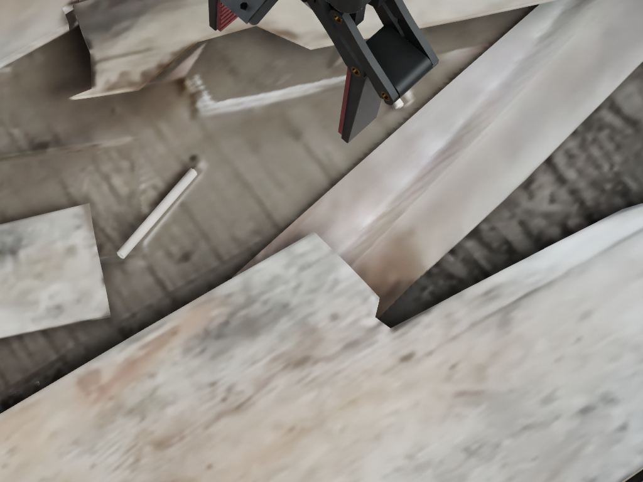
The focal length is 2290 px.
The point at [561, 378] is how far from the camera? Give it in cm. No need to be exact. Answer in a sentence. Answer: In camera coordinates, the point at [561, 378] has a depth of 116cm.
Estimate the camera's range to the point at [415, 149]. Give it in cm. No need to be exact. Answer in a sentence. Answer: The z-distance from the camera to the point at [415, 149] is 123cm.
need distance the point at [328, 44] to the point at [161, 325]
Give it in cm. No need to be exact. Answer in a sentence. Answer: Taking depth into account, the point at [328, 44] and the point at [161, 325] are 19cm apart.
